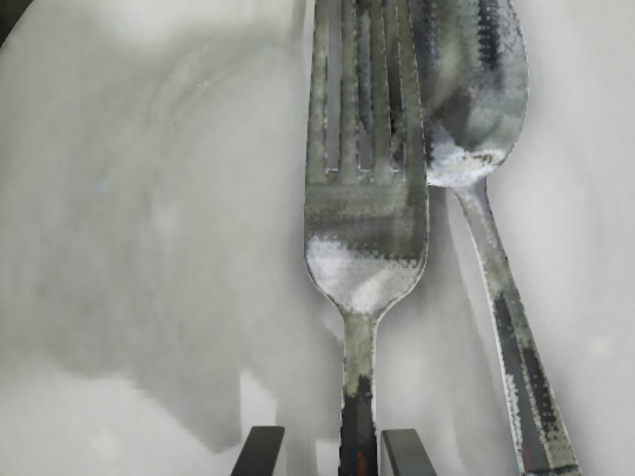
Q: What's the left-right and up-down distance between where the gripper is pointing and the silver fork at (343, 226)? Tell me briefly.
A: Move 0.2cm right and 5.0cm up.
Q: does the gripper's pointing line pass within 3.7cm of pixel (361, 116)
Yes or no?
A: No
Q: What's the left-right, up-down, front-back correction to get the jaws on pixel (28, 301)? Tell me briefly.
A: Head 6.4cm left, 3.4cm up and 0.6cm forward.
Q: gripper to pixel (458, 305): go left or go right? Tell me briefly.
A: Right.
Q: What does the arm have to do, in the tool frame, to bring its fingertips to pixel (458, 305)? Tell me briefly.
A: Go 2.8cm right, 3.2cm up and 1.5cm forward.
